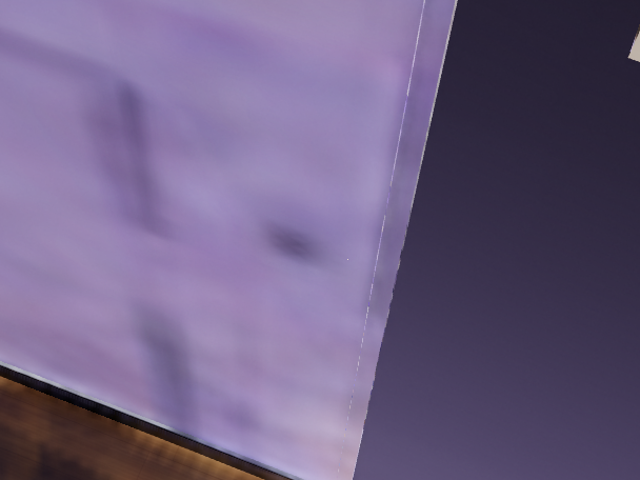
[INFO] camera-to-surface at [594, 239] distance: 1.43 metres.
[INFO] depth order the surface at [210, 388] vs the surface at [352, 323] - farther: The surface at [210, 388].
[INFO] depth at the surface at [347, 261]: 1.83 metres.
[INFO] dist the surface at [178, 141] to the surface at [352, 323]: 0.45 metres.
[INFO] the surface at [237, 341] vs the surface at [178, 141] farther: The surface at [237, 341].
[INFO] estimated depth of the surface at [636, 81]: 1.17 metres.
